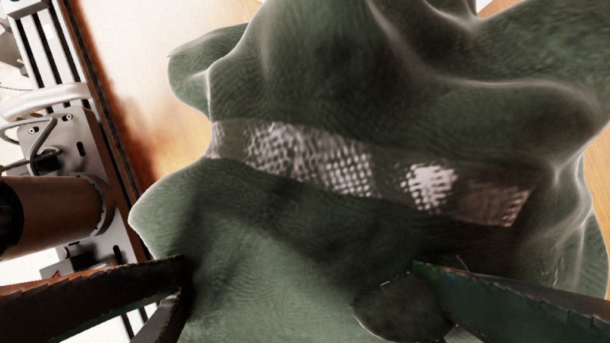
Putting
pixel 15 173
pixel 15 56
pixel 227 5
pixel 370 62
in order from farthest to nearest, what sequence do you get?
pixel 15 56, pixel 227 5, pixel 15 173, pixel 370 62

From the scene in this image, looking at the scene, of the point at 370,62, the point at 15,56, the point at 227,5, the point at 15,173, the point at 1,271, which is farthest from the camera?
the point at 1,271

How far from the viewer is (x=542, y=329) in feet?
0.079

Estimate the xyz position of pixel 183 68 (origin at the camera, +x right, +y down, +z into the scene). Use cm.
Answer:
(-5.5, -4.6, 8.4)

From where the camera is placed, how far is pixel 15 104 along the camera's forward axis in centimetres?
18.9

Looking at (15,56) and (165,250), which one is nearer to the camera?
(165,250)

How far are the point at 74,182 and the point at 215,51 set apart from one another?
7.56 inches

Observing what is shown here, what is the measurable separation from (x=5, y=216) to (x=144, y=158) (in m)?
0.113

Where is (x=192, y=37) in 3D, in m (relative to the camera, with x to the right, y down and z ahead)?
(-0.139, -0.166, 0.231)

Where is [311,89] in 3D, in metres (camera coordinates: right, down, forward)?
(0.002, -0.021, 0.049)

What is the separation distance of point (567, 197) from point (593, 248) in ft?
0.090

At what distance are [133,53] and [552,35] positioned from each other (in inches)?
13.81

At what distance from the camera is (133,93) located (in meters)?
0.229

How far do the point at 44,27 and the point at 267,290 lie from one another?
377mm

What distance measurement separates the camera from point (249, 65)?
59 millimetres

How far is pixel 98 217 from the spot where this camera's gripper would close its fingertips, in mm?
211

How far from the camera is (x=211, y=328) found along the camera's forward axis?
2.52 inches

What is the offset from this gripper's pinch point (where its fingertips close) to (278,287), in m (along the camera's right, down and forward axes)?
(-0.004, -0.001, -0.015)

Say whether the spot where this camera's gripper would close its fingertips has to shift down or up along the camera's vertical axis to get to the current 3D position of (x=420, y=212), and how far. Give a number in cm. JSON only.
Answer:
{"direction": "up", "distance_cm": 2.8}

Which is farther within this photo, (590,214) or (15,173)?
(15,173)

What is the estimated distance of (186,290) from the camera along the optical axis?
0.209ft

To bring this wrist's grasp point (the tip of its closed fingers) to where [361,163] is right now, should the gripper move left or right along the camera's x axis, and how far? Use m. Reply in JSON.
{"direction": "right", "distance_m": 0.020}

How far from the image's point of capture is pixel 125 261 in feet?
0.601

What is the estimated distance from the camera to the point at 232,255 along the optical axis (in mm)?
64

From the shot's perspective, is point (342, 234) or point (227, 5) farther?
point (227, 5)

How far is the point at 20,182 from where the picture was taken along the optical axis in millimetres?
135

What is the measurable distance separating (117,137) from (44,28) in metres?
0.142
